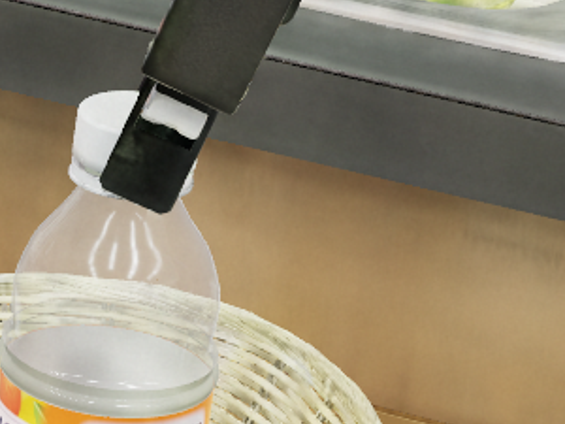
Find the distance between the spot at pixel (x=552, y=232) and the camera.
1.39 metres

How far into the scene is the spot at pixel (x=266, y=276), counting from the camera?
1.44 metres

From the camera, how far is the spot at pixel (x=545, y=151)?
1.35 metres

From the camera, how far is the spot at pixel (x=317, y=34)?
1.40 metres

